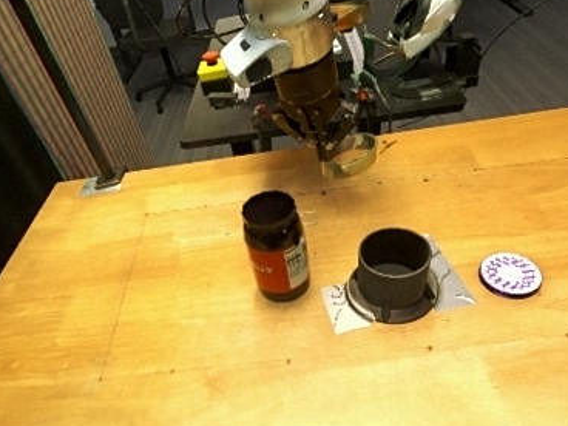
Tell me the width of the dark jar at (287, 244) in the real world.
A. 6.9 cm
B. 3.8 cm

A.

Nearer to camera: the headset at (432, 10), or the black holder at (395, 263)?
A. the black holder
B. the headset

A.

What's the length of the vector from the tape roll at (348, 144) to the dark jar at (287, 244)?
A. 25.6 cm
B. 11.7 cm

A.

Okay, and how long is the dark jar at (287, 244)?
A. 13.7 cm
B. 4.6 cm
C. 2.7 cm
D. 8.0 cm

A.

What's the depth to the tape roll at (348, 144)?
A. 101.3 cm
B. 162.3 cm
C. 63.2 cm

C.

